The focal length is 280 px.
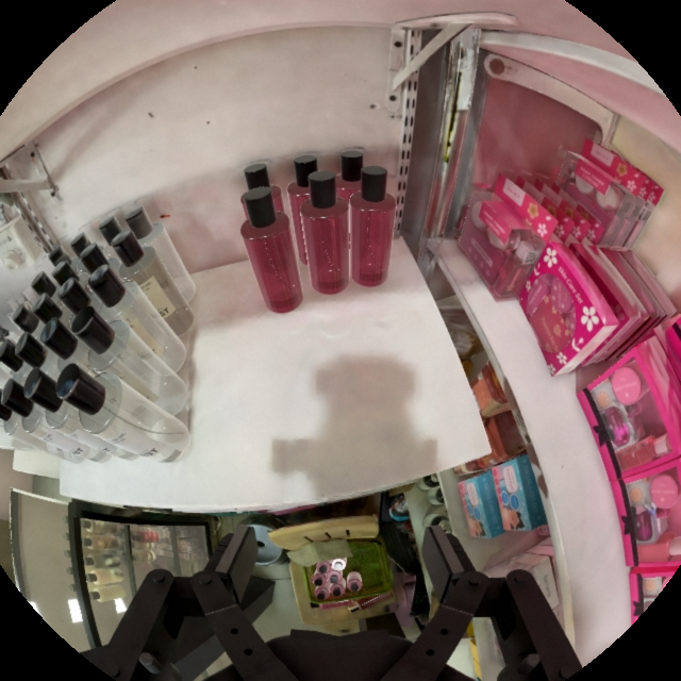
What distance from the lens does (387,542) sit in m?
1.076

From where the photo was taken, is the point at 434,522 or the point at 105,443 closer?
the point at 105,443

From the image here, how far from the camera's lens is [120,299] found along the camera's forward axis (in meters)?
0.213

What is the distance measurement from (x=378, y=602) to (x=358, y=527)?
1.709 ft

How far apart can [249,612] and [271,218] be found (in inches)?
52.71

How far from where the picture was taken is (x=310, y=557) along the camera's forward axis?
790mm

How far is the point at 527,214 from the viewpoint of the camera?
302 mm

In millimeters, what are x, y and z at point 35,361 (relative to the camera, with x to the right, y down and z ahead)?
(-313, 21, 165)

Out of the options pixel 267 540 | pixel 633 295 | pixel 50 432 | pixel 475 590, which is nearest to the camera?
pixel 475 590

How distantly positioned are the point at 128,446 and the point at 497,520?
1.980 feet

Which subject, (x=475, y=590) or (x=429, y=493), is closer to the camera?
(x=475, y=590)

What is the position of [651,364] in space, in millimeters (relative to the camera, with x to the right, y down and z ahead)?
(334, 26, 166)

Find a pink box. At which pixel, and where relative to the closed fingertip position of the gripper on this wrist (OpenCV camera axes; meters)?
(634, 327), offset (0.387, -0.119, 0.103)

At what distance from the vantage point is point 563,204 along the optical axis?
0.300 m

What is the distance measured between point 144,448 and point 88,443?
0.230 feet

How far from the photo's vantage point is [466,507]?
506 mm

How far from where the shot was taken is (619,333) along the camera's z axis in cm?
23.1

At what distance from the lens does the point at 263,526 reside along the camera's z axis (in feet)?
3.702

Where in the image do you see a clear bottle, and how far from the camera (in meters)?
(122, 412), 0.164 meters
